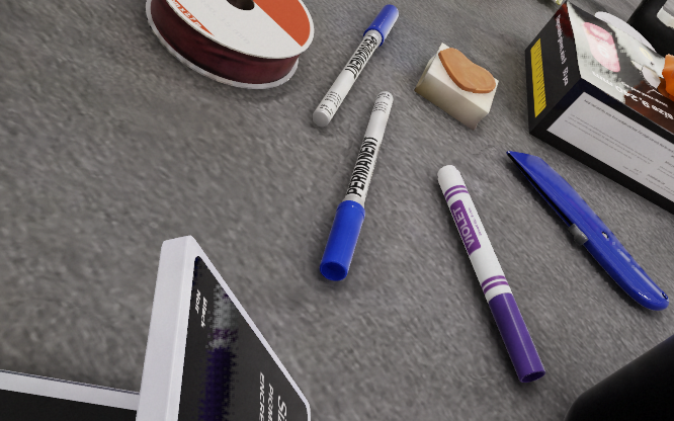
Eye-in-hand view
the purple marker at [475, 249] → the blue utility knife at [635, 278] length: 129 mm
farther from lens, the permanent marker at [331, 105] or the block at [438, 86]: the block
closer one (the spot at pixel [15, 181], the blue utility knife at [635, 278]): the spot at pixel [15, 181]
depth to the box at [574, 99]: 496 mm
proximity winner the spot at pixel [526, 289] vs the spot at pixel [186, 151]: the spot at pixel [186, 151]
farther of the spot at pixel [182, 387] and the purple marker at [475, 249]: the purple marker at [475, 249]
